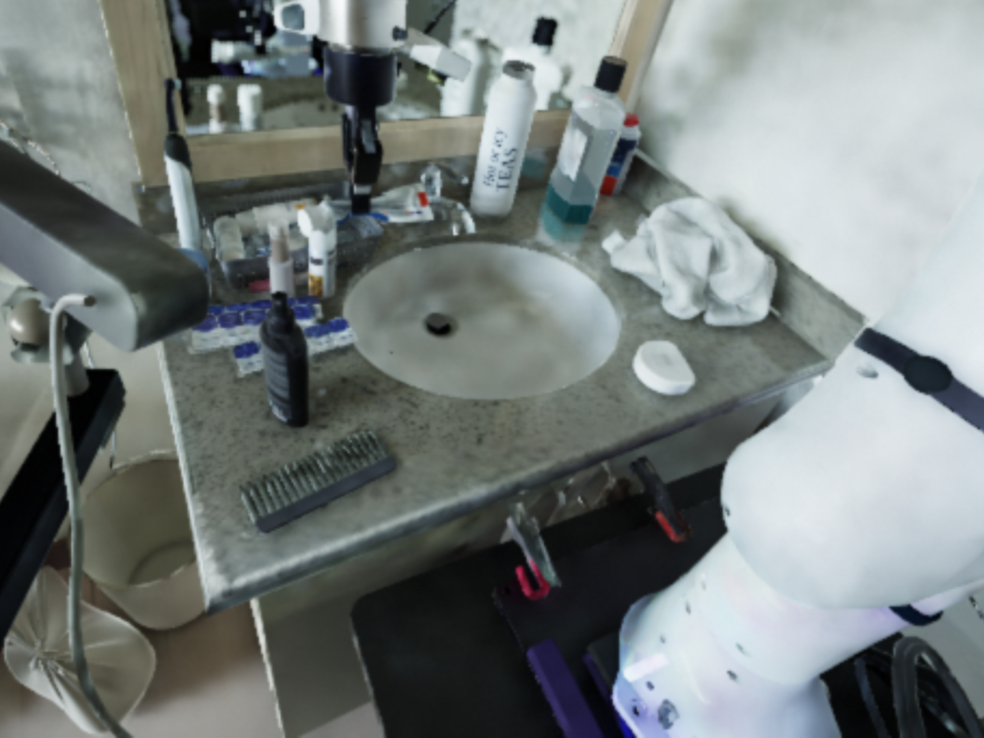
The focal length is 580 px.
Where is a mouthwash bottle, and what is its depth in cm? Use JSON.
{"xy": [581, 165], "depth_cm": 97.0}
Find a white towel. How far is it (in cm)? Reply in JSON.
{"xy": [713, 268], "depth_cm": 92.5}
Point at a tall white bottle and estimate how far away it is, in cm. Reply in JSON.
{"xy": [510, 115], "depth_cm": 88.1}
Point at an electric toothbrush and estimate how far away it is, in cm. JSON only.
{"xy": [184, 203], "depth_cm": 74.8}
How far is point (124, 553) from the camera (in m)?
1.24
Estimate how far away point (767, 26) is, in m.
0.87
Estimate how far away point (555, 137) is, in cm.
106.7
